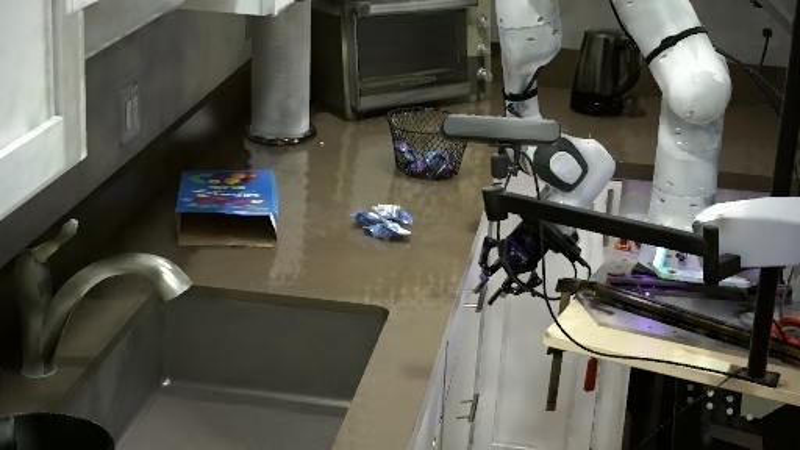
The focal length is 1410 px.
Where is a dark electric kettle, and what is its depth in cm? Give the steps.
Location: (597, 63)
Endpoints: (602, 102), (616, 28)
Span in pixels = √((616 − 602)² + (102 − 28)²) = 75 px
True span ≈ 18.3 cm
Depth = focal length × true span ÷ span in pixels = 1410 × 18.3 ÷ 75 = 344.0 cm
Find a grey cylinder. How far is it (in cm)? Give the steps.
Location: (277, 42)
Endpoints: (251, 67), (308, 67)
Span in pixels = 308 − 251 = 57 px
True span ≈ 12.3 cm
Depth = focal length × true span ÷ span in pixels = 1410 × 12.3 ÷ 57 = 304.3 cm
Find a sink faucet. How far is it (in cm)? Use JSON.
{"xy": [36, 336], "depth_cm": 194.0}
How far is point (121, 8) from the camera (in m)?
1.618
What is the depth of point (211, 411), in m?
2.294
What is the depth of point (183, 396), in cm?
234.0
